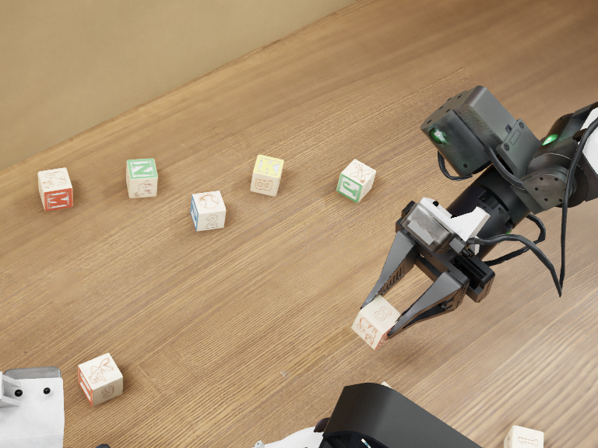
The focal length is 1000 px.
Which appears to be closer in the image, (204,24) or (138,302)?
(138,302)

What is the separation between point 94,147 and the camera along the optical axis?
1.123 m

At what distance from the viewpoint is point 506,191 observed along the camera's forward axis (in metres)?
0.913

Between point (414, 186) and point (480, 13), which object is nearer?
point (414, 186)

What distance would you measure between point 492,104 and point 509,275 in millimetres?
251

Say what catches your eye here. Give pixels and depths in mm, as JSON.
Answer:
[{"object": "yellow topped block", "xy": [264, 175], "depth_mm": 1092}, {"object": "white block", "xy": [52, 189], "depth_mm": 1032}]

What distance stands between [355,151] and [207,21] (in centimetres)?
23.1

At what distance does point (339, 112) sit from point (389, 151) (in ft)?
0.272

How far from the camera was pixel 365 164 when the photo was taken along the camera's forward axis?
1170 millimetres

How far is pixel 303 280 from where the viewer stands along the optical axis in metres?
1.041

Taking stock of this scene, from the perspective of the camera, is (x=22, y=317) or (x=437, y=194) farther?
(x=437, y=194)

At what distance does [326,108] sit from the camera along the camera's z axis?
1.225 m

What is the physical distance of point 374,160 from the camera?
117.7 centimetres

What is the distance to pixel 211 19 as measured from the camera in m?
1.179

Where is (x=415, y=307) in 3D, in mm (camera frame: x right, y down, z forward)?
(103, 74, 890)

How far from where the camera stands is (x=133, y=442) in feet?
2.921

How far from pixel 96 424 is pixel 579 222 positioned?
23.49 inches

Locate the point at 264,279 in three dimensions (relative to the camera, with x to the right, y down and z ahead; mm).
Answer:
(-36, 57, 1034)
